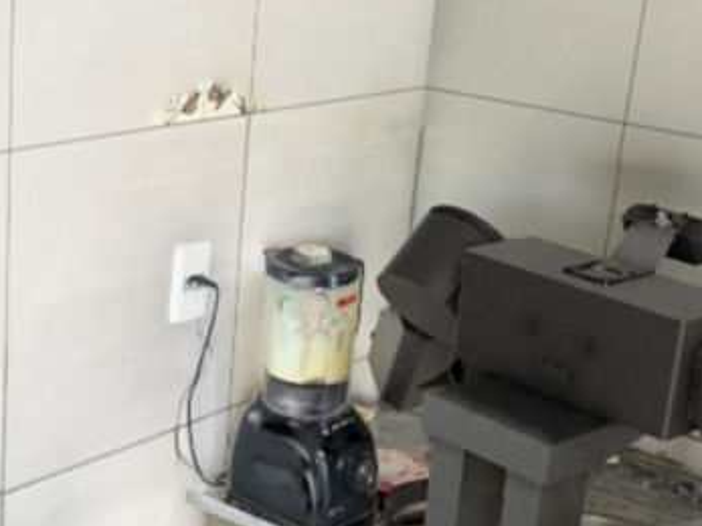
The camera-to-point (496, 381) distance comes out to 143 centimetres.
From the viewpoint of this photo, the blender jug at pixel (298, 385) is 199 centimetres away.
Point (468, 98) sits 235 centimetres from the camera.
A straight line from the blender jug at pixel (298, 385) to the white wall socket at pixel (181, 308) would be 20 centimetres long.
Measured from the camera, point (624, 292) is 136 centimetres away.
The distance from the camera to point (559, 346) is 139 centimetres.
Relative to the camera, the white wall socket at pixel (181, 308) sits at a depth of 199 centimetres.
